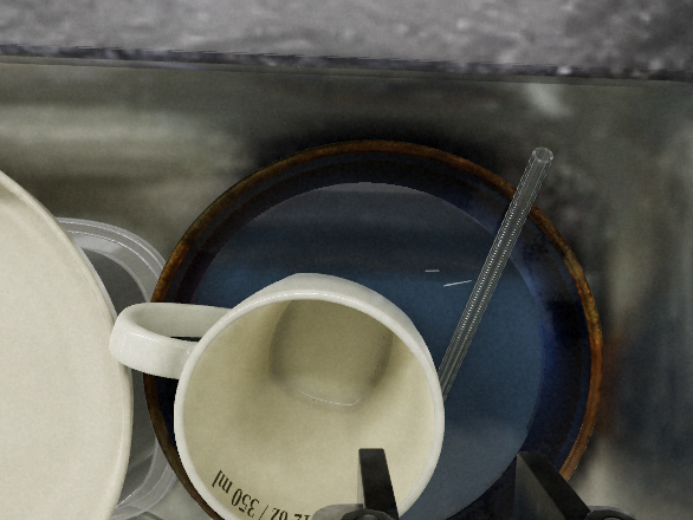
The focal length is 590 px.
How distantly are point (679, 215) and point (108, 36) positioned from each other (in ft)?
0.681

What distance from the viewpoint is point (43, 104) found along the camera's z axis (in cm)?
28.0

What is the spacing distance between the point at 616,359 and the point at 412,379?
0.332 feet

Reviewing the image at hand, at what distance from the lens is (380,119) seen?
0.277 meters

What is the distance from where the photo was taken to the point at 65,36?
6.23 inches

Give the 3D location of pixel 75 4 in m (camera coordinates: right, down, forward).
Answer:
(-0.070, -0.066, 0.157)

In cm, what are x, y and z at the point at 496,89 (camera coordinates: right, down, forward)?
(5.5, -6.2, 21.4)

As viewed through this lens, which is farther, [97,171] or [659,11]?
[97,171]

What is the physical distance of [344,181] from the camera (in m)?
0.287

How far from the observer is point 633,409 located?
253 mm

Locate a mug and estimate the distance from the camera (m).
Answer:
(304, 448), 0.264 m

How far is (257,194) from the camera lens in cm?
28.4

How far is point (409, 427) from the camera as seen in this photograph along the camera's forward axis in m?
0.235

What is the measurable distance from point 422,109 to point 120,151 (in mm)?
155

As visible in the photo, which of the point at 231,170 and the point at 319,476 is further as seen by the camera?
the point at 231,170

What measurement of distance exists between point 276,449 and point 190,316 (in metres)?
0.069

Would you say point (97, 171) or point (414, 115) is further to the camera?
point (97, 171)

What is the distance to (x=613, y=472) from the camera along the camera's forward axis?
26.7 centimetres

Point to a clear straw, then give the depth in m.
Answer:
(522, 197), 0.264 m
